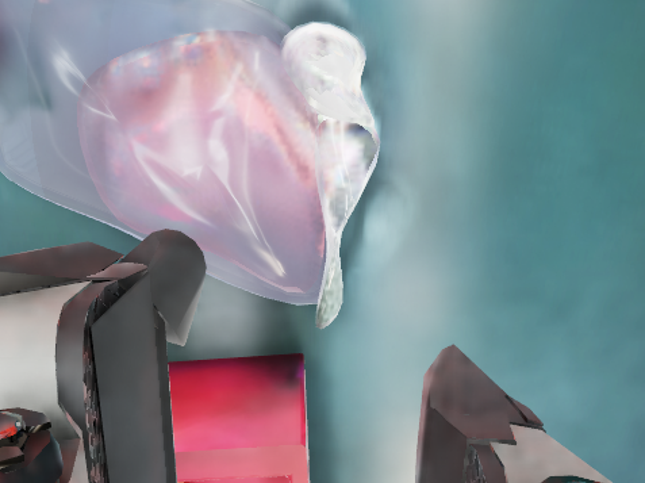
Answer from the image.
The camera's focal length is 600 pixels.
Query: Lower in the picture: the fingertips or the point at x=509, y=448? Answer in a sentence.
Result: In the picture, the point at x=509, y=448 appears lower than the fingertips.
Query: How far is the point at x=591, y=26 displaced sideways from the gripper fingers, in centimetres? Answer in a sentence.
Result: The left/right displacement of the point at x=591, y=26 relative to the tool tip is 7.1 centimetres right.
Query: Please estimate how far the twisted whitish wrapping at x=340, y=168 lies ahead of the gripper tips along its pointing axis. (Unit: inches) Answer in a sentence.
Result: The twisted whitish wrapping at x=340, y=168 lies ahead of the gripper tips, along the gripper axis, by 2.3 inches.
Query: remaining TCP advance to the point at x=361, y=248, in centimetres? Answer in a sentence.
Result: The approach-axis offset between the TCP and the point at x=361, y=248 is 6.9 centimetres.
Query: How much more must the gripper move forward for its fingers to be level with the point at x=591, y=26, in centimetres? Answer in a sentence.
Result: The fingertips would draw even with the point at x=591, y=26 after a forward move of 6.9 centimetres.
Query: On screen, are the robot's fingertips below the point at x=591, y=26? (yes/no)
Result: Yes.
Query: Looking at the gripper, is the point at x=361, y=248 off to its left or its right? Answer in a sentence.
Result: To line up with the point at x=361, y=248, the gripper must shift right.
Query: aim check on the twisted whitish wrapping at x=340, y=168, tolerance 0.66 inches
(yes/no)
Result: No
